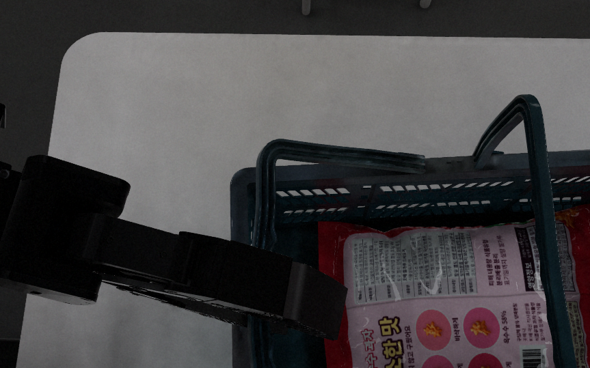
Quick check: how far is the spot at (532, 236) from the white wire rack near (425, 3) in millimeters? Just the number. 1035
Quick check: how far is the spot at (526, 334) from the spot at (560, 360) in millimeters? Just the number. 204
Quick check: how far is the spot at (223, 54) from the spot at (423, 304) in millimeters? Just the number. 307
Quick check: how far is the spot at (503, 278) from the spot at (27, 186) in millimeters? Just the number. 375
